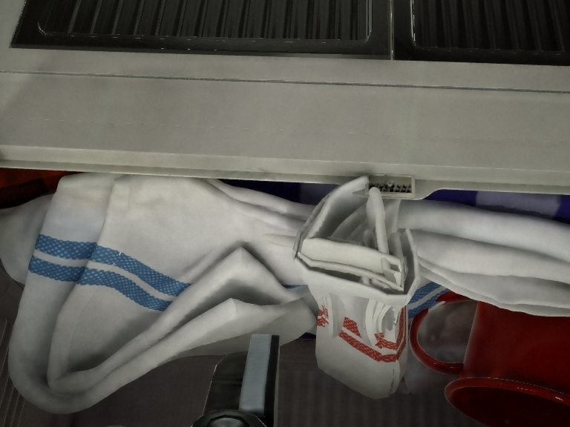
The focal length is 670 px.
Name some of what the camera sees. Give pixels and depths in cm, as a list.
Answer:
- white tea towel (372, 360): 36.4 cm

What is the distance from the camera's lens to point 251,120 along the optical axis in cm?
31.6

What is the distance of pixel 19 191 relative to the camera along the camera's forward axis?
375 mm

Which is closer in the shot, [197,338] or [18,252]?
[197,338]

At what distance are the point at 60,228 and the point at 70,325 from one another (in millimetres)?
57

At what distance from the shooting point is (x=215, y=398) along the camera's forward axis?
0.129m

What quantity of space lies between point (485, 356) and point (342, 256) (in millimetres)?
129

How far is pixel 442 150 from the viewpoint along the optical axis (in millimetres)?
305

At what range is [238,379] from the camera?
137 millimetres

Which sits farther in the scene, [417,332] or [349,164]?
[417,332]

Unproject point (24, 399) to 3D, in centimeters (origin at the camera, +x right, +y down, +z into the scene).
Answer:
(-17.9, 12.8, 45.8)

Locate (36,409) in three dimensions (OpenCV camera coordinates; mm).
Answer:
(-180, 142, 483)

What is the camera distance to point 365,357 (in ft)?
1.201

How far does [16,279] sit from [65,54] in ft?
0.434

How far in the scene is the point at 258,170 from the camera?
1.034 feet

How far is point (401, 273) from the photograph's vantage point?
285 mm

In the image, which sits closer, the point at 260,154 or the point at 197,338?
the point at 260,154

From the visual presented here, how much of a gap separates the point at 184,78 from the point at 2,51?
9.7 centimetres
